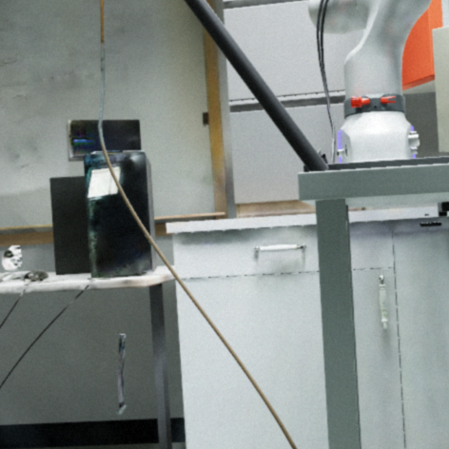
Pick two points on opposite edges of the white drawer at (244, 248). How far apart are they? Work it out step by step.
Real size ≈ 12.5 cm
Edges: (244, 229), (246, 274)
Apparent size = √((246 - 244)² + (274 - 229)²) = 45 px
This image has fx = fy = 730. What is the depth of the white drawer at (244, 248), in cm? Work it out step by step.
Depth = focal length · real size / apparent size = 730 · 12.5 / 45 = 202.8 cm
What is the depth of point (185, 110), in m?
2.957
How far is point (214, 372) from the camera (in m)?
2.022
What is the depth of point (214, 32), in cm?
100.2
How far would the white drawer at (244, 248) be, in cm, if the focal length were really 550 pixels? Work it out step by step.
Depth = focal length · real size / apparent size = 550 · 12.5 / 45 = 152.8 cm
